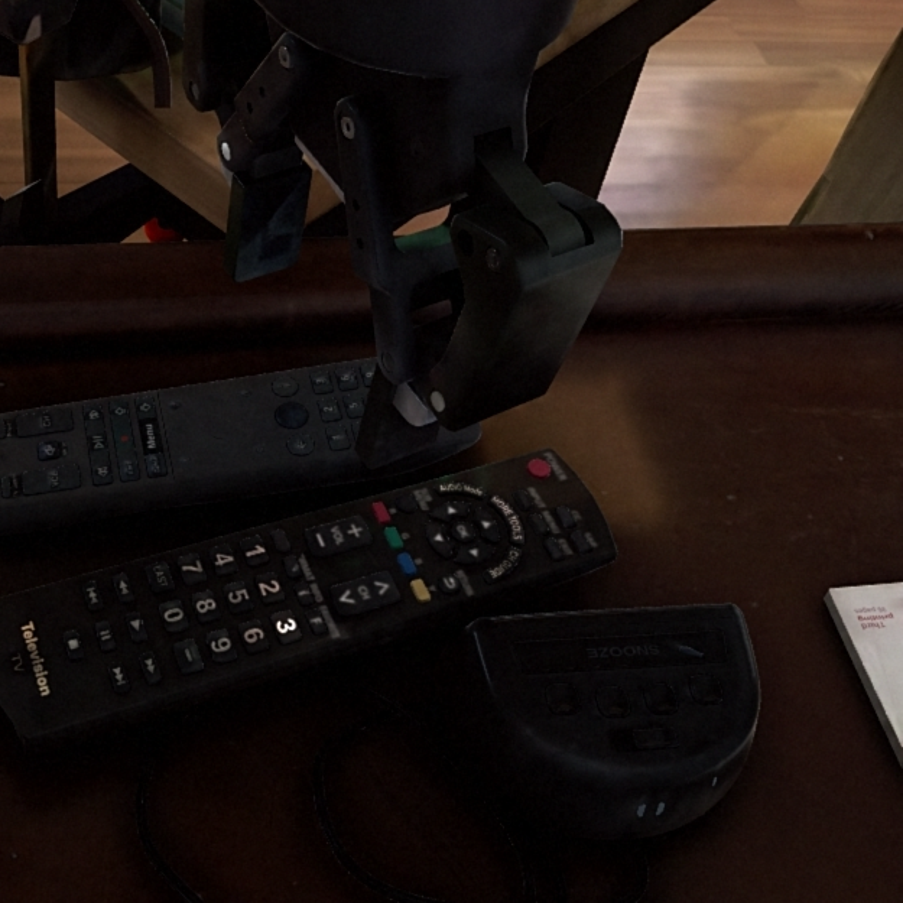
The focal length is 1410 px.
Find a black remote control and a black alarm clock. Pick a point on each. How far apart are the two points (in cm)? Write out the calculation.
Black remote control: at (286, 575), depth: about 45.6 cm
Black alarm clock: at (593, 731), depth: about 41.5 cm
Difference in the image plane: about 10.0 cm
Depth difference = 45.6 - 41.5 = 4.1 cm
Distance = sqrt(difference in the image plane^2 + depth difference^2) = sqrt(10.0^2 + 4.1^2) = 10.8 cm
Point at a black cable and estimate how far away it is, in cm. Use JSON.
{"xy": [512, 825], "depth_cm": 42.3}
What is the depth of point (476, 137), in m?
0.29
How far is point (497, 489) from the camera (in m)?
0.49
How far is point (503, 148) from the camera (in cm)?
28.8
